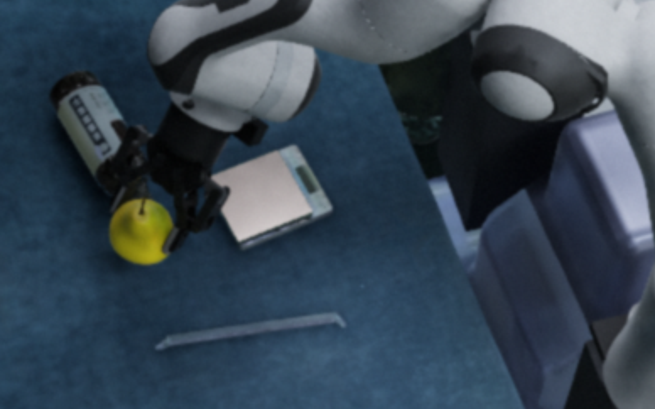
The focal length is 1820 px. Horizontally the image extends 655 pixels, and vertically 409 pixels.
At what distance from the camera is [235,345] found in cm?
209.6

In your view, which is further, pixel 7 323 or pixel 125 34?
pixel 125 34

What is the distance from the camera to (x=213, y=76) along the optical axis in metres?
1.840

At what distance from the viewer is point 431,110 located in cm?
308.6

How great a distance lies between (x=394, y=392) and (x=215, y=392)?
20.3cm

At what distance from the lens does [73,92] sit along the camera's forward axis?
2201mm

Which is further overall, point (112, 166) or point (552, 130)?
point (552, 130)

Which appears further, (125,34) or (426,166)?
(426,166)

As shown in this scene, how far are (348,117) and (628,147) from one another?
1.138 ft

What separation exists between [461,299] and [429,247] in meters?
0.079

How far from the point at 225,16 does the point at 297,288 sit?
18.19 inches

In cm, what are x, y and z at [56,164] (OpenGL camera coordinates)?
(-33.0, 4.8, -222.2)

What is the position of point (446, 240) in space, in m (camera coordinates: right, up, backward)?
(0.142, -0.043, -2.179)

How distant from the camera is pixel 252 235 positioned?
2.156 m

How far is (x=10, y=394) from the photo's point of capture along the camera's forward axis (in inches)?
80.95

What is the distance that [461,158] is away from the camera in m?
2.511

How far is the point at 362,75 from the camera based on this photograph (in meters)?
2.306
